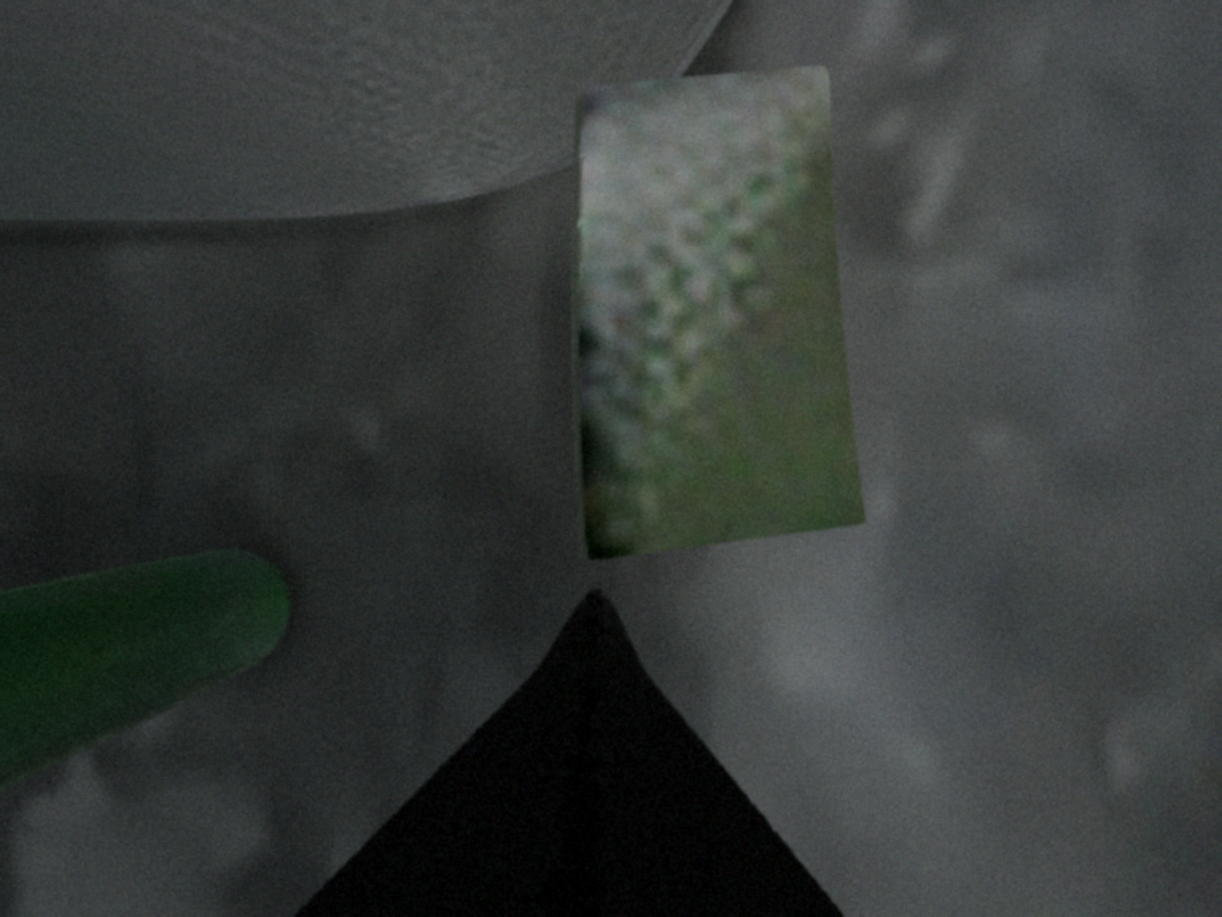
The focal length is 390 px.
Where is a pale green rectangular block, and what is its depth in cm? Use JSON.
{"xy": [661, 225], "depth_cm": 9.0}
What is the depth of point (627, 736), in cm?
4.5
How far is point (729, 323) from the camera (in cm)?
8.8
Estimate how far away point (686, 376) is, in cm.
8.7
